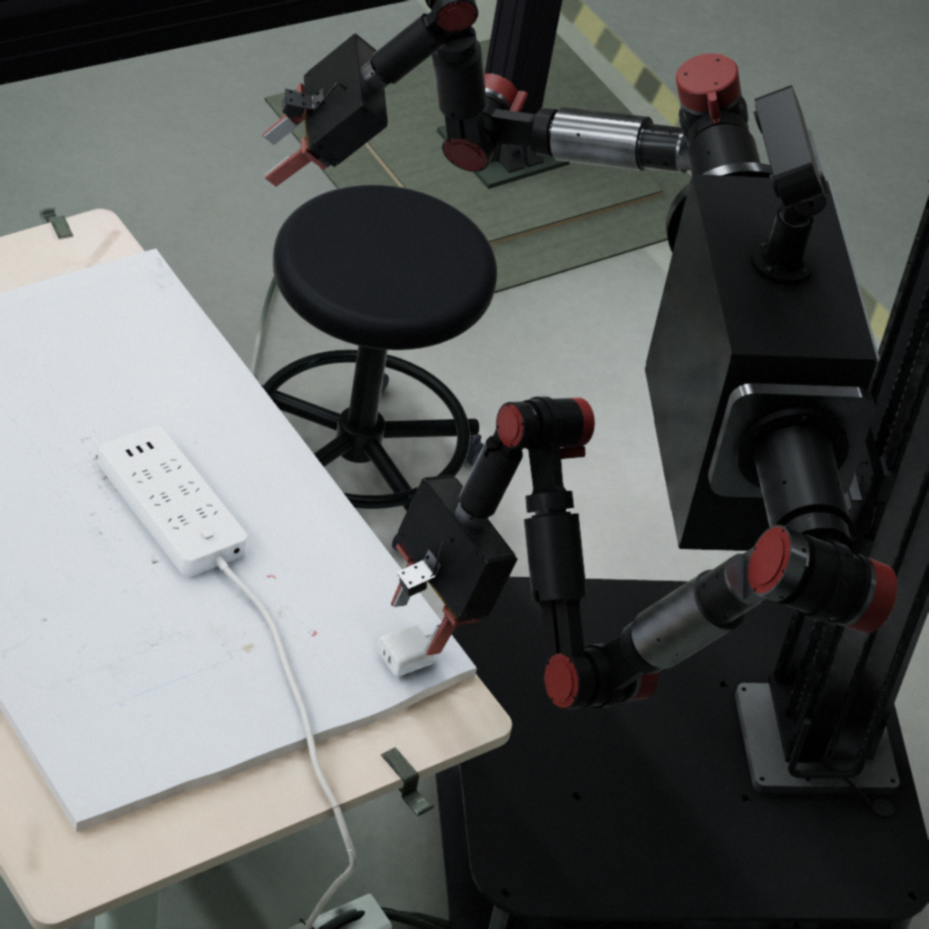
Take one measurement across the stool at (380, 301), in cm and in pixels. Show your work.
True size ≈ 47.7 cm
Opposite edges: (364, 508), (390, 185)
Apparent size = √((390 - 364)² + (508 - 185)²) = 324 px
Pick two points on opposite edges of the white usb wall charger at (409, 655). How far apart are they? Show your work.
True size ≈ 5.0 cm
Opposite edges: (400, 629), (415, 670)
Apparent size = √((415 - 400)² + (670 - 629)²) = 44 px
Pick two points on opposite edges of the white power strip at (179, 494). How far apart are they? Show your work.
True size ≈ 9.2 cm
Opposite edges: (143, 523), (202, 477)
Apparent size = √((202 - 143)² + (523 - 477)²) = 75 px
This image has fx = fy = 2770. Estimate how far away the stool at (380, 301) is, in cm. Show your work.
Depth = focal length · true size / apparent size = 2770 · 47.7 / 324 = 407.8 cm
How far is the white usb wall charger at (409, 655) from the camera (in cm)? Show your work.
Depth = focal length · true size / apparent size = 2770 · 5.0 / 44 = 314.8 cm
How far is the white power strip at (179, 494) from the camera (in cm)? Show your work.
Depth = focal length · true size / apparent size = 2770 · 9.2 / 75 = 339.8 cm
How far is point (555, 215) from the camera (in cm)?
474.8
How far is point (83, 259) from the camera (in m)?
3.606
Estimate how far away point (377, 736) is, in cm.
311.1
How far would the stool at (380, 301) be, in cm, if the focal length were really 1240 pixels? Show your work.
Depth = focal length · true size / apparent size = 1240 · 47.7 / 324 = 182.6 cm
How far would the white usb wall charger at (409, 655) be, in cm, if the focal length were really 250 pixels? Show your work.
Depth = focal length · true size / apparent size = 250 · 5.0 / 44 = 28.4 cm
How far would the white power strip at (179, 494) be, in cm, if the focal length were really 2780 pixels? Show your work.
Depth = focal length · true size / apparent size = 2780 · 9.2 / 75 = 341.0 cm
